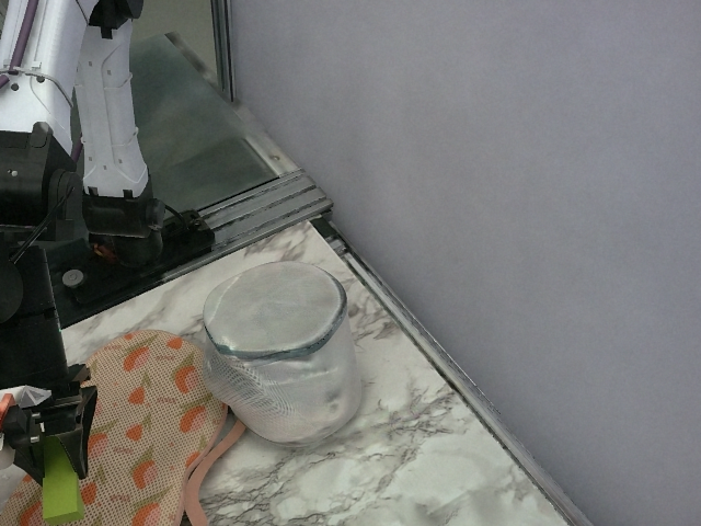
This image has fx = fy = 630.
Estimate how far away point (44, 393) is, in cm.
45.5
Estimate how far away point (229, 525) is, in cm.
67.3
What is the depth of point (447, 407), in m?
0.782
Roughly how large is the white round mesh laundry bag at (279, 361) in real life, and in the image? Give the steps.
Physical size: about 21.5 cm
Edges: (263, 264), (293, 446)
Apparent size = sqrt((293 - 263)^2 + (446 - 264)^2) = 184 px
